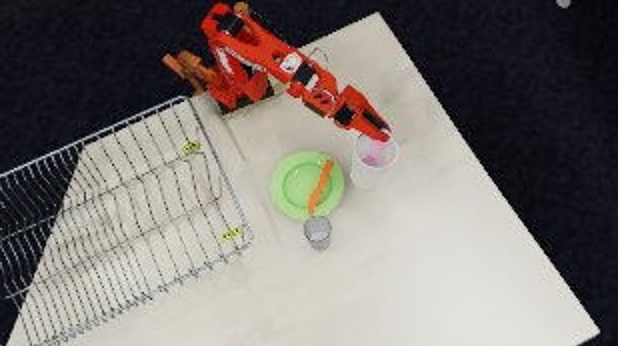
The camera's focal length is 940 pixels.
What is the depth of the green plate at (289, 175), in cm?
162.2
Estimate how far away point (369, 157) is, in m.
1.540
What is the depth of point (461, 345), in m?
1.527
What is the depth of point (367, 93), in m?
1.737
